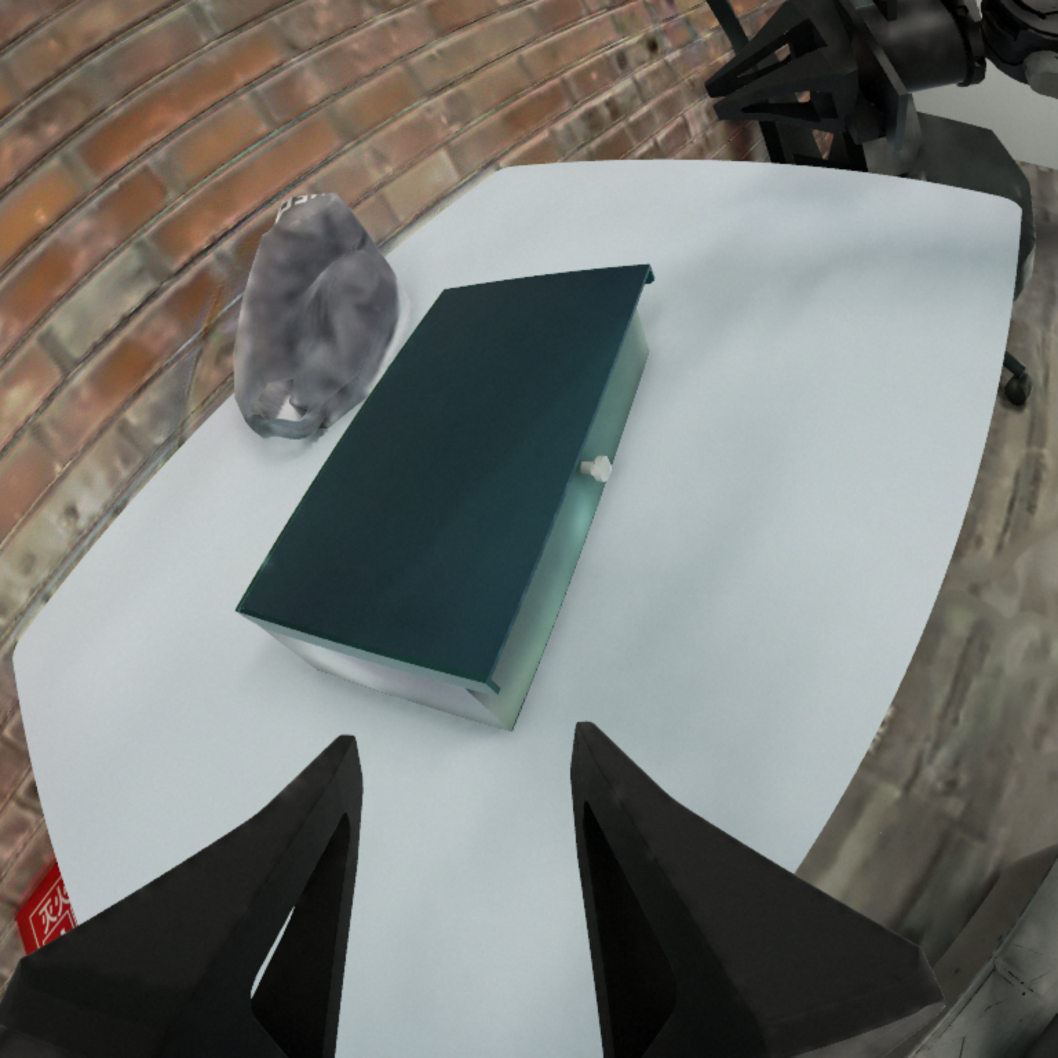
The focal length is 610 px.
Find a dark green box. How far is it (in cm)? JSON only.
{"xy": [470, 462], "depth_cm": 26.4}
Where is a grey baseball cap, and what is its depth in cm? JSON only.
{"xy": [324, 327], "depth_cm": 43.5}
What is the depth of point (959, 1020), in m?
0.341
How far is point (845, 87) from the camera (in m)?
0.222
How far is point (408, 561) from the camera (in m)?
0.243
